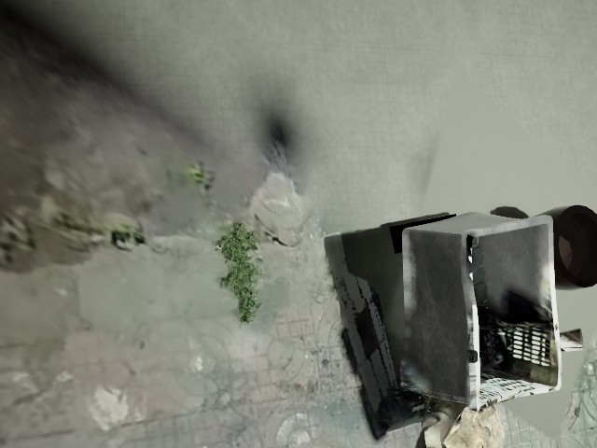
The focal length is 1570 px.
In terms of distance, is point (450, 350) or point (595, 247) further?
point (595, 247)

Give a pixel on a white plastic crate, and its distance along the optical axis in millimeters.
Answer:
(521, 359), 4631 millimeters

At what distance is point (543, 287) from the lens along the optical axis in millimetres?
4518

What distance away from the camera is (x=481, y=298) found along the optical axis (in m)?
4.673

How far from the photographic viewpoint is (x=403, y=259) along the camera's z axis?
449.7cm

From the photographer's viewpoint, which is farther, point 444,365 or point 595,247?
point 595,247

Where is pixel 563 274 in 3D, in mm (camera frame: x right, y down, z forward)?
(784, 150, 4649)

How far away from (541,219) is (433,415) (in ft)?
2.149

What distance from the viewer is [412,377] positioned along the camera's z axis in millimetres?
4512

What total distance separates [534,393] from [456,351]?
1.012 feet

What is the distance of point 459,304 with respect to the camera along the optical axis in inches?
171.06

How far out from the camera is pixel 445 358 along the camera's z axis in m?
4.415

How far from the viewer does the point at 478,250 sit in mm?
4664

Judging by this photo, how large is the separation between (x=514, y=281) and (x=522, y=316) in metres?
0.106

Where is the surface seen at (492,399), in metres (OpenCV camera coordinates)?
(0.548, 0.493, 4.434)

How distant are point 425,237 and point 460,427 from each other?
569mm

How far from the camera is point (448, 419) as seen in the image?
14.989 ft
